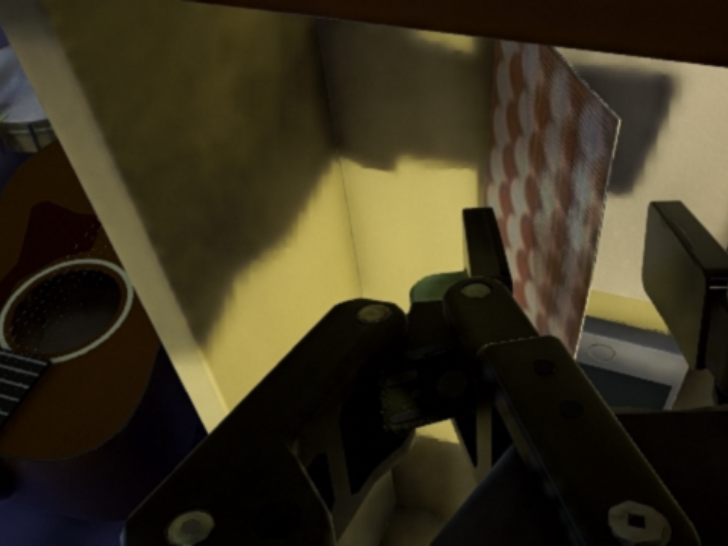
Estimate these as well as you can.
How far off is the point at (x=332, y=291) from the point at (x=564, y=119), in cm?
About 11.8 cm

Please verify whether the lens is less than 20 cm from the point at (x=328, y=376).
Yes

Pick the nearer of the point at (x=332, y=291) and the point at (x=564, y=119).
The point at (x=564, y=119)

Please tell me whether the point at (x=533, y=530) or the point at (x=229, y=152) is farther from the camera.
The point at (x=229, y=152)

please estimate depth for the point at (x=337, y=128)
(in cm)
About 21.7 cm

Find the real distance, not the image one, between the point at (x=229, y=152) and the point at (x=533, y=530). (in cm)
About 11.8 cm

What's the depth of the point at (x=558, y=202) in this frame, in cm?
About 16.4 cm

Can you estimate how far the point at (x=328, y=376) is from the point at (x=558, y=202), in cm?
About 8.3 cm

